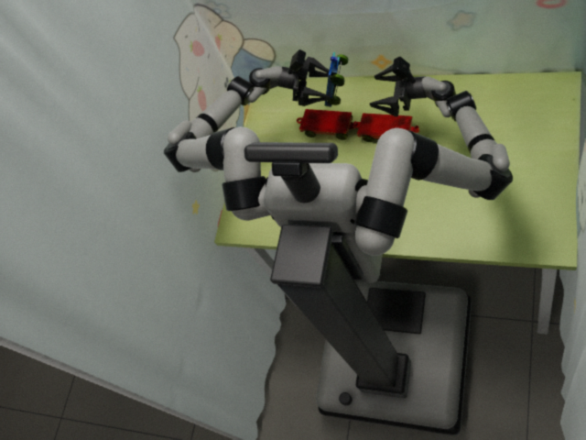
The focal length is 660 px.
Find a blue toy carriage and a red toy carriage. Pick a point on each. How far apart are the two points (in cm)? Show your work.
Blue toy carriage: at (331, 83), depth: about 175.8 cm
Red toy carriage: at (336, 124), depth: about 200.6 cm
Offset across the image: about 7.6 cm
Depth offset = 200.6 - 175.8 = 24.8 cm
Total distance = sqrt(offset across the image^2 + depth offset^2) = sqrt(7.6^2 + 24.8^2) = 25.9 cm
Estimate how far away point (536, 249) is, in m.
1.71
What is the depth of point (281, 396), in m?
2.50
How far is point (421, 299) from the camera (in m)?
2.29
